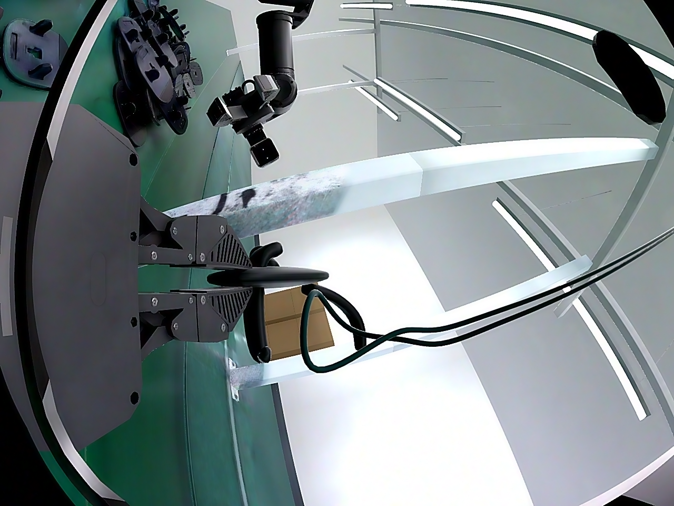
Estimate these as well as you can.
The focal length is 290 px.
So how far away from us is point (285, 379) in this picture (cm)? Roughly 65.2 cm from the viewpoint.
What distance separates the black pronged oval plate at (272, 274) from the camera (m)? Looks like 0.205 m.
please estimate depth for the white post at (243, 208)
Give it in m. That's 0.291 m.
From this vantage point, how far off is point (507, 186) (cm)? It's about 118.7 cm away.
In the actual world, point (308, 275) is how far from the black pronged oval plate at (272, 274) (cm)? My estimate is 4.2 cm.
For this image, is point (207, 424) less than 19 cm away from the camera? no
